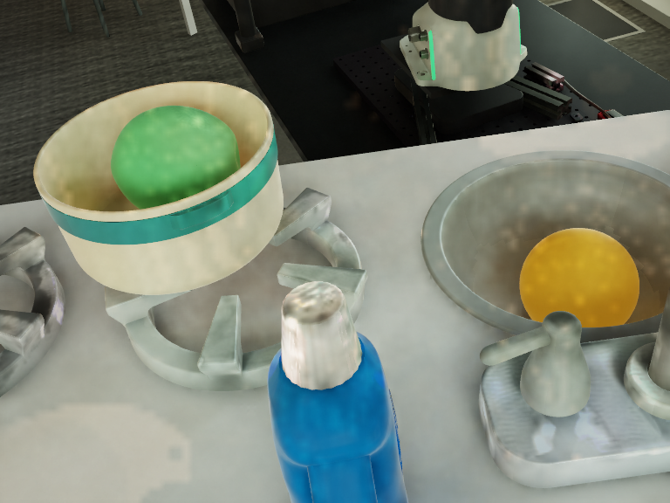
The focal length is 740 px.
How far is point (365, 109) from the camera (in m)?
1.28
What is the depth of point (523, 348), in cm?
28.4
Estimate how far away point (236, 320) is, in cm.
36.2
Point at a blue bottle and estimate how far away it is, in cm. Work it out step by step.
Location: (352, 423)
Endpoints: (272, 432), (395, 415)
Span in the image = √((395 - 272)² + (432 - 415)²) = 124 px
Physical span ≈ 4.1 cm
Distance = focal length · physical span / span in the image = 740 · 4.1 / 124 = 24.5 cm
